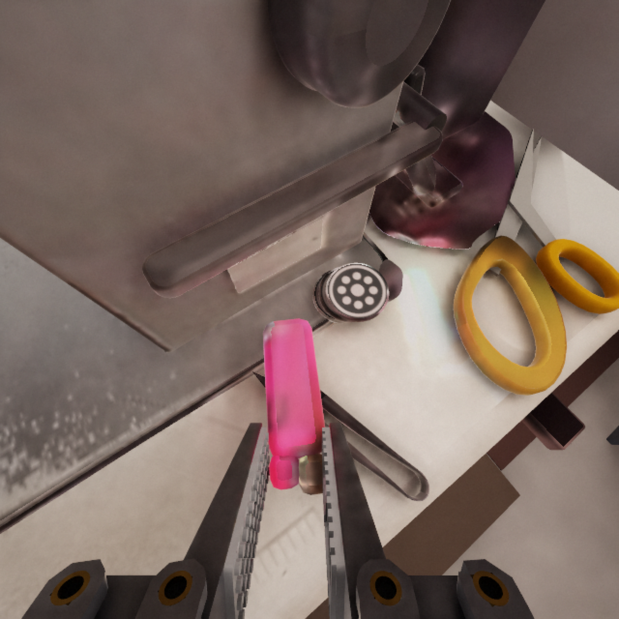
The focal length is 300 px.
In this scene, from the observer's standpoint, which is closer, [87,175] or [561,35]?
[87,175]

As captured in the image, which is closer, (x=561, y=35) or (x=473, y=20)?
(x=473, y=20)

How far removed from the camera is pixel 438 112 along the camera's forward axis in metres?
0.123

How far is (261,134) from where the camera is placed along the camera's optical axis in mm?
97

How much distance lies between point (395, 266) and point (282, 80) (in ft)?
0.441

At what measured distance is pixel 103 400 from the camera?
16.0 centimetres

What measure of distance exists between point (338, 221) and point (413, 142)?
5.6 cm

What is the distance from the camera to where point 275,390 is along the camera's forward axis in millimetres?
128

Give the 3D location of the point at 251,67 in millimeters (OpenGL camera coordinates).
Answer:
(-16, 65, -80)

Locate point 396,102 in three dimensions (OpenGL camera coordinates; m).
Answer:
(0.035, 0.085, -0.121)

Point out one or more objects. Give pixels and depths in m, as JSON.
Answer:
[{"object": "grey machine", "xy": [340, 173], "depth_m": 0.114}, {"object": "black thread snips", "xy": [330, 403], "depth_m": 0.156}, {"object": "yellow handled scissors", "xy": [543, 368], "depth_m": 0.162}]

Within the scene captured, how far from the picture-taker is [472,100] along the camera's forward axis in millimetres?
207

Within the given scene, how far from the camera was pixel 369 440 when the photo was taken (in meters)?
0.149

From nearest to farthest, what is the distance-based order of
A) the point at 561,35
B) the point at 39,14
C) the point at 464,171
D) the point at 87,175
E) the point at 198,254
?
the point at 39,14 < the point at 87,175 < the point at 198,254 < the point at 464,171 < the point at 561,35

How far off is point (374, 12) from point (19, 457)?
0.745ft

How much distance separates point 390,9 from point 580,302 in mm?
201

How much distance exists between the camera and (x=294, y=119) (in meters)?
0.100

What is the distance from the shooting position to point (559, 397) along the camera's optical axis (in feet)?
2.984
